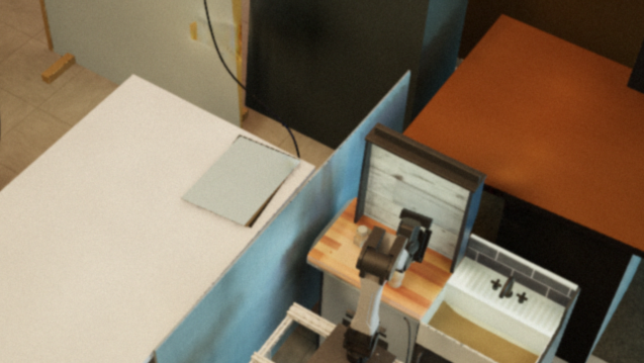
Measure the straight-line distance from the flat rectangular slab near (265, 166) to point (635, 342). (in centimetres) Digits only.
148

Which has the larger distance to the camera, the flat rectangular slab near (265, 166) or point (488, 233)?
point (488, 233)

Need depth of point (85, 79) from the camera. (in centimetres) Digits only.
440

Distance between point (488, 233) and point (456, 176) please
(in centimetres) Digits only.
108

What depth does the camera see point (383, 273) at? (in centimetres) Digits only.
263

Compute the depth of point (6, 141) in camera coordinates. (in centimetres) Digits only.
416

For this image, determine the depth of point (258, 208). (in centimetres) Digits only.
306

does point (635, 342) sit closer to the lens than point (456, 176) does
No

